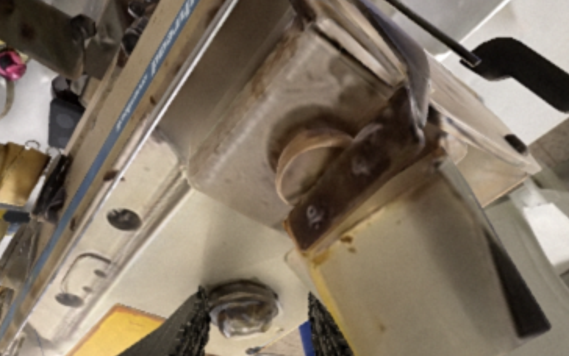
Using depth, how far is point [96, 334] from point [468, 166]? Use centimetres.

15.6 cm

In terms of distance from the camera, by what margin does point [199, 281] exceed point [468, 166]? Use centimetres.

2.9 cm

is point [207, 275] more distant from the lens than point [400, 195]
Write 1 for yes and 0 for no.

1

